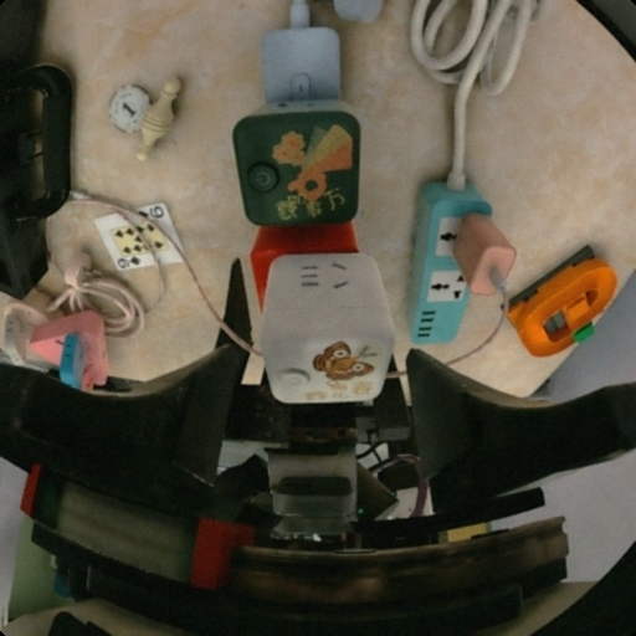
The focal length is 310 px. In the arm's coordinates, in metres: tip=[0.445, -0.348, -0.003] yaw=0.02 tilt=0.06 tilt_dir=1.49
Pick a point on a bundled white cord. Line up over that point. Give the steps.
Bundled white cord: at (485, 42)
Spot straight below the gripper: (322, 284)
Offset right in the picture ~ 0.094 m
Offset up in the picture ~ 0.143 m
Picture right, in the arm's axes = (cos(yaw), sin(yaw)) = (cos(0.02), sin(0.02)) = (1.000, 0.020)
Picture up, in the arm's axes = (-sin(yaw), cos(yaw)) = (-0.020, 1.000)
Move = offset right * picture right + offset up * picture up = 0.094 * (1.000, 0.020) + 0.143 * (-0.020, 1.000) = (0.091, 0.145) m
New position = tip + move = (0.445, -0.348) + (0.091, 0.145) = (0.536, -0.203) m
Length of the move = sqrt(0.091**2 + 0.145**2) = 0.171 m
Already lined up (within 0.02 m)? 0.171 >= 0.02, so no
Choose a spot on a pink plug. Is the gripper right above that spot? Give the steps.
Pink plug: at (483, 271)
Spot straight below the gripper: (322, 284)
Offset right in the picture ~ 0.105 m
Offset up in the picture ~ 0.003 m
Picture right, in the arm's axes = (cos(yaw), sin(yaw)) = (cos(0.02), sin(0.02)) = (1.000, 0.020)
Picture up, in the arm's axes = (-sin(yaw), cos(yaw)) = (-0.020, 1.000)
Move = offset right * picture right + offset up * picture up = 0.105 * (1.000, 0.020) + 0.003 * (-0.020, 1.000) = (0.105, 0.005) m
New position = tip + move = (0.445, -0.348) + (0.105, 0.005) = (0.550, -0.343) m
Length of the move = sqrt(0.105**2 + 0.005**2) = 0.105 m
Lined up (within 0.02 m)? 0.105 >= 0.02, so no
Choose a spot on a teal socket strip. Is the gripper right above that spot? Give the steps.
Teal socket strip: at (432, 260)
Spot straight below the gripper: (322, 284)
Offset right in the picture ~ 0.086 m
Offset up in the picture ~ -0.022 m, ignoring height (the point only appears above the landing spot because of the viewpoint)
Picture right, in the arm's axes = (cos(yaw), sin(yaw)) = (cos(0.02), sin(0.02)) = (1.000, 0.020)
Picture up, in the arm's axes = (-sin(yaw), cos(yaw)) = (-0.020, 1.000)
Move = offset right * picture right + offset up * picture up = 0.086 * (1.000, 0.020) + (-0.022) * (-0.020, 1.000) = (0.086, -0.020) m
New position = tip + move = (0.445, -0.348) + (0.086, -0.020) = (0.531, -0.368) m
Length of the move = sqrt(0.086**2 + (-0.020)**2) = 0.088 m
Lined up (within 0.02 m)? 0.088 >= 0.02, so no
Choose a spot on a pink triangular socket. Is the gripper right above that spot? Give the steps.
Pink triangular socket: at (45, 344)
Spot straight below the gripper: (322, 284)
Offset right in the picture ~ -0.356 m
Offset up in the picture ~ -0.113 m
Picture right, in the arm's axes = (cos(yaw), sin(yaw)) = (cos(0.02), sin(0.02)) = (1.000, 0.020)
Picture up, in the arm's axes = (-sin(yaw), cos(yaw)) = (-0.020, 1.000)
Move = offset right * picture right + offset up * picture up = -0.356 * (1.000, 0.020) + (-0.113) * (-0.020, 1.000) = (-0.354, -0.120) m
New position = tip + move = (0.445, -0.348) + (-0.354, -0.120) = (0.091, -0.468) m
Length of the move = sqrt((-0.354)**2 + (-0.120)**2) = 0.374 m
Lined up (within 0.02 m)? 0.374 >= 0.02, so no
